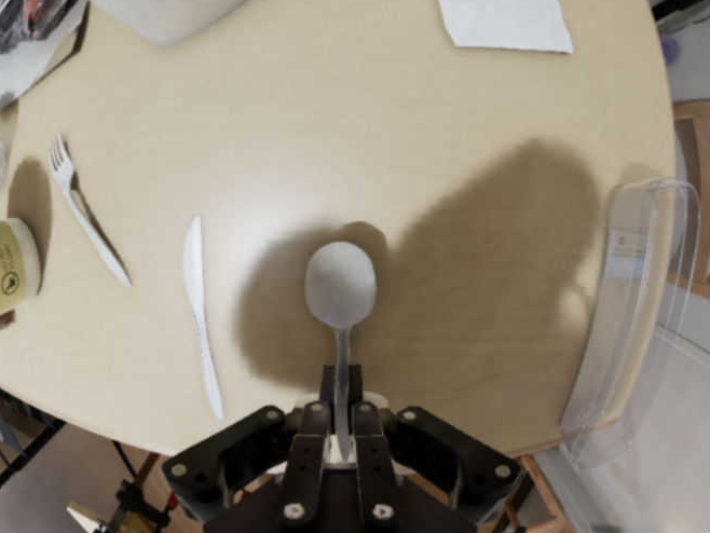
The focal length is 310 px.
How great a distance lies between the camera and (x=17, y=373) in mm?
222

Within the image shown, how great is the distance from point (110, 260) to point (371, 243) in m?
0.19

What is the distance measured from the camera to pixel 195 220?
180 millimetres

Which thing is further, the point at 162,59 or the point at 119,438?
the point at 119,438

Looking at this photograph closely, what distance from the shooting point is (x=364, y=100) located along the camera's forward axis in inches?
6.53

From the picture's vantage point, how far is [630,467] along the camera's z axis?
704mm

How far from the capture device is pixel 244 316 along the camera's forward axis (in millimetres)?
198

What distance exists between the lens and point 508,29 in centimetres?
14.9

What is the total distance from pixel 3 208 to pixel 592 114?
1.787 ft

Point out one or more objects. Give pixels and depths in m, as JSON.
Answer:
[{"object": "wooden chair", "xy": [550, 525], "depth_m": 0.808}, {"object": "clear plastic container", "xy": [633, 234], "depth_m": 0.149}]

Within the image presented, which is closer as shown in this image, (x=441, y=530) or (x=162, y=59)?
(x=441, y=530)

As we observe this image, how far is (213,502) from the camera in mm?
77

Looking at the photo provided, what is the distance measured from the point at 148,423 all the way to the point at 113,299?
0.423 ft

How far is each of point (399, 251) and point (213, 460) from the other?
14.9 centimetres

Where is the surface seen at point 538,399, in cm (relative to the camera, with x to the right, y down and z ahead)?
(16.1, 11.6, 22.3)

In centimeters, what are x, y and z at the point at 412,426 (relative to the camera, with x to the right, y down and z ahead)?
(2.3, 6.4, 11.3)

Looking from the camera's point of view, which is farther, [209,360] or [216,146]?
[209,360]

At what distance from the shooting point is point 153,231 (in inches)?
7.19
